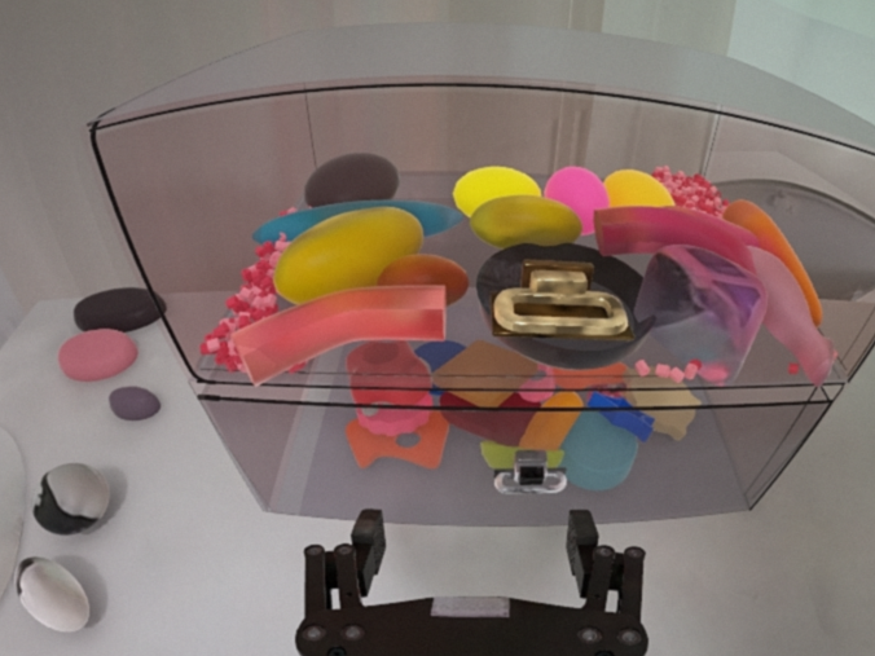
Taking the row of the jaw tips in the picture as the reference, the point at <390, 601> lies below it.
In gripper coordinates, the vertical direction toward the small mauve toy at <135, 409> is down.
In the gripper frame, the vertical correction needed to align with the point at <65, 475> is 31mm down.
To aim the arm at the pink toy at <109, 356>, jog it 347mm to the left and 17mm up.
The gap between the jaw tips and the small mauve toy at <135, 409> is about 318mm.
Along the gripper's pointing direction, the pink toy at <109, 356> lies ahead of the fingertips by 189mm.
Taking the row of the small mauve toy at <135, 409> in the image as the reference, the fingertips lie below it.
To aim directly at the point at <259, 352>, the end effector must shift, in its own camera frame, up.
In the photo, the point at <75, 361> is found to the left of the gripper.
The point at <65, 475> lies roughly 287mm from the fingertips.
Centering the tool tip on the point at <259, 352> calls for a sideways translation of 84mm to the left.
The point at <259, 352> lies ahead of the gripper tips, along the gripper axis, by 18mm.
